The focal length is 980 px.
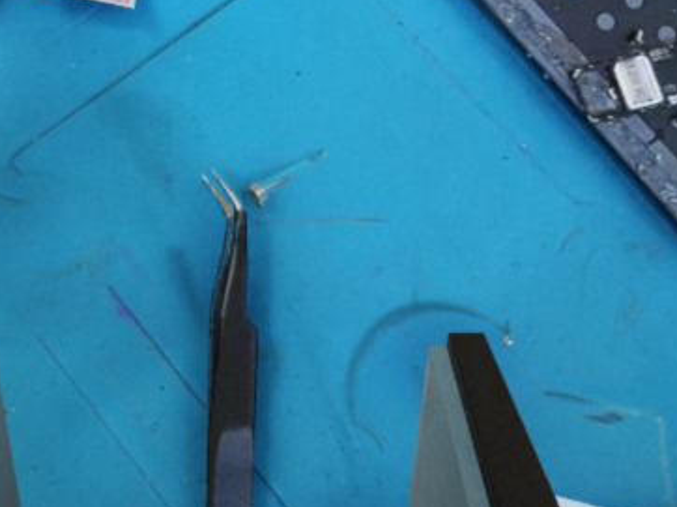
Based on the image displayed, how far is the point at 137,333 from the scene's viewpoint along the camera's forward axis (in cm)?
21.8

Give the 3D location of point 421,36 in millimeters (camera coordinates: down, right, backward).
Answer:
(-54, 21, -244)

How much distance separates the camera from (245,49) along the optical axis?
0.24m

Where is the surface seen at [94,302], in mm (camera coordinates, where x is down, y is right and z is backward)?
(11, -56, -219)

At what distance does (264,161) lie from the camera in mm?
232

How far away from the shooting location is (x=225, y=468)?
8.13 inches

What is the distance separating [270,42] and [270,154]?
30 mm

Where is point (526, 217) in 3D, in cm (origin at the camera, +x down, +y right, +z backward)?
(-0.9, 4.3, -23.4)

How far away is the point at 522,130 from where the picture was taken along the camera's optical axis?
240 millimetres

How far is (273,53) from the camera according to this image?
0.785 feet

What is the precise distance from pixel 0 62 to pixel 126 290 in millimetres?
66

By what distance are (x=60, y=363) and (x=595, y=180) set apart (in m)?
0.13

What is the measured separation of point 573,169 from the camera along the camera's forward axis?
23.9 cm

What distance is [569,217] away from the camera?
0.23m

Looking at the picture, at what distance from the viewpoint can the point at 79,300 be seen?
21.9 cm
